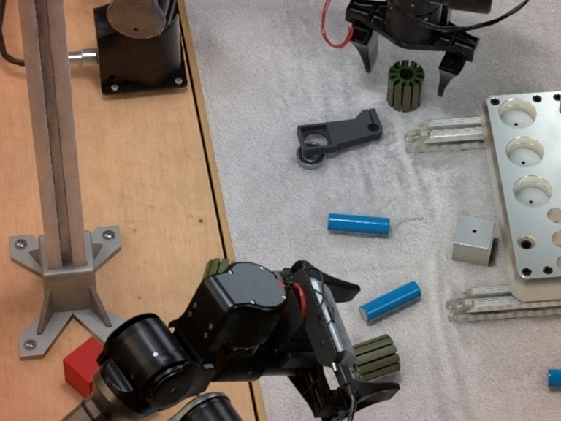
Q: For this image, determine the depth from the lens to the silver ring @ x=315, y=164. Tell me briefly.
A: Maybe 271 cm.
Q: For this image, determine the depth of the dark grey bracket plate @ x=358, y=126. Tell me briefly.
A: Maybe 274 cm.
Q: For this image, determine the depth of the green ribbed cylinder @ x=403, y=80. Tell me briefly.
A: Maybe 274 cm.
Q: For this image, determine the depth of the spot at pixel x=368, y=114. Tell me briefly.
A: Maybe 275 cm.
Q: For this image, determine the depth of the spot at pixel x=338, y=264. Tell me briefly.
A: Maybe 265 cm.
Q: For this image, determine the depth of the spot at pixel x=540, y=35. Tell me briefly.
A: Maybe 284 cm.
